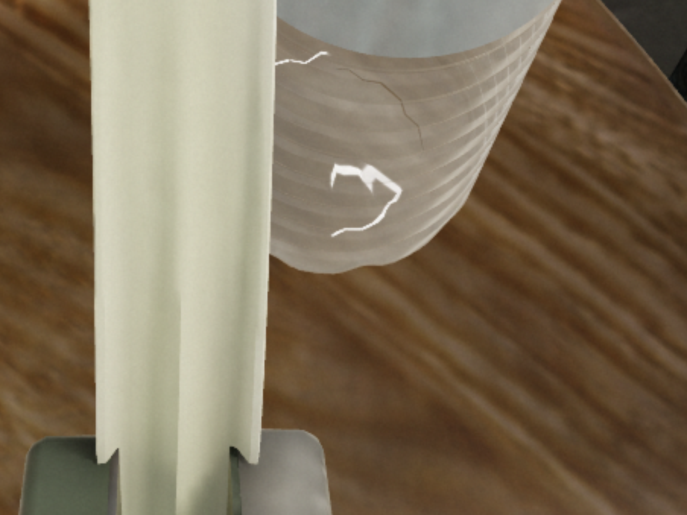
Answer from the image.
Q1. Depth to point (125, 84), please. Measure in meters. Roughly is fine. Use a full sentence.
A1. Seen from the camera, point (125, 84) lies at a depth of 0.09 m.

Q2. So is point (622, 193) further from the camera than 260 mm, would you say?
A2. yes

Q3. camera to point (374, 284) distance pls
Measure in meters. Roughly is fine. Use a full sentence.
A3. Looking through the camera, point (374, 284) is about 0.34 m away.

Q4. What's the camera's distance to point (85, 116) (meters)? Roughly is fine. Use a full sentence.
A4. Along the camera's viewing axis, point (85, 116) is 0.35 m out.

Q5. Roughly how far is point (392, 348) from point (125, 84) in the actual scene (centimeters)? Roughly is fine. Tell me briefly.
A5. Straight-line distance, point (392, 348) to point (125, 84): 25 cm.

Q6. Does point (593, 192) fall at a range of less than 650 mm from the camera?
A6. yes

